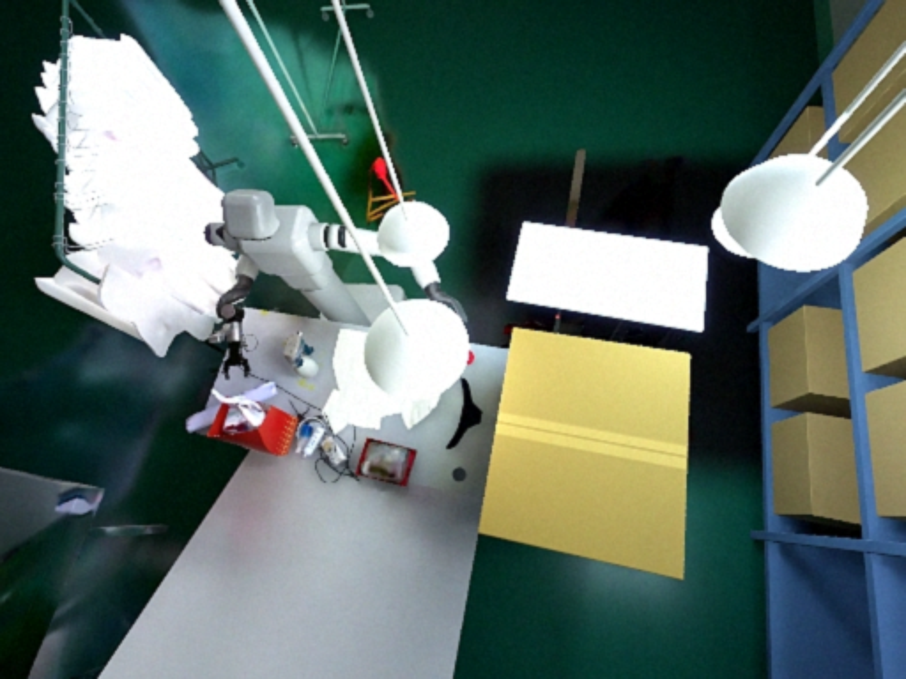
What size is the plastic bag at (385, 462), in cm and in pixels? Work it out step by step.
Actual span ~ 17.5 cm
Opposite edges: (364, 458), (407, 466)
Span in pixels = sqrt((407 - 364)**2 + (466 - 458)**2) = 44 px
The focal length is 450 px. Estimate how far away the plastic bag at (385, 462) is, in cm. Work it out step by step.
Distance from the camera = focal length * actual span / span in pixels = 450 * 17.5 / 44 = 179.0 cm
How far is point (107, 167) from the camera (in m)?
1.861
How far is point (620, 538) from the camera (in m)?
1.112
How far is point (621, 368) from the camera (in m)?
1.261
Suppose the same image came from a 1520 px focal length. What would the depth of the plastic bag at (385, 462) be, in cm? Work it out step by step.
Distance from the camera = focal length * actual span / span in pixels = 1520 * 17.5 / 44 = 604.5 cm
